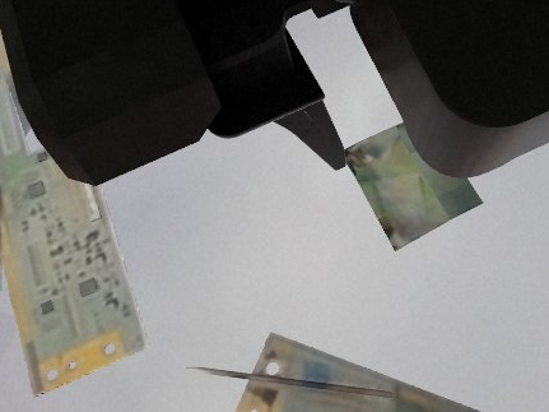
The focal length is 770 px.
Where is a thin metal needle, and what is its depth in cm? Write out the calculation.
Position in the image: (213, 371)
Opposite edges: (186, 368), (392, 395)
Size in the image = sqrt((392 - 186)^2 + (395 - 368)^2) = 208 px
Real size: about 7.0 cm
Distance from the camera = focal length * real size / size in the image = 770 * 7.0 / 208 = 25.9 cm
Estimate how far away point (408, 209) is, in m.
0.281
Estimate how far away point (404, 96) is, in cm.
14.0
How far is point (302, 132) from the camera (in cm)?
22.0
